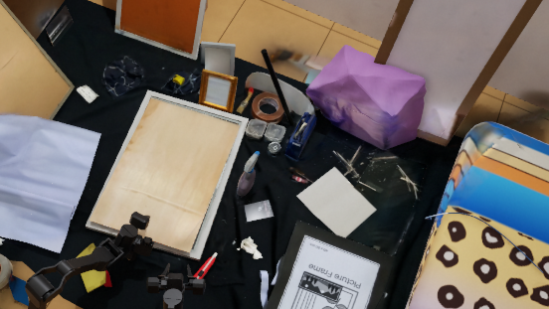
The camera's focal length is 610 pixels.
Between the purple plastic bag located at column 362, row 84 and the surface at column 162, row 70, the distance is eighty-eight centimetres.
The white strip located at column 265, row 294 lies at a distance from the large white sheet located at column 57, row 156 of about ninety-four centimetres.
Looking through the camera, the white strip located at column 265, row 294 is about two hundred nineteen centimetres away.
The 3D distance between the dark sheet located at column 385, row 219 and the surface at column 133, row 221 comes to ninety-six centimetres.
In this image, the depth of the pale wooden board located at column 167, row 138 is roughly two hundred forty-three centimetres.
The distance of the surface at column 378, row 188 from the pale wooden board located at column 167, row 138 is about eighty-six centimetres.
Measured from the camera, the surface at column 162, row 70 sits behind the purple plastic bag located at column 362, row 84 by thirty-four centimetres.
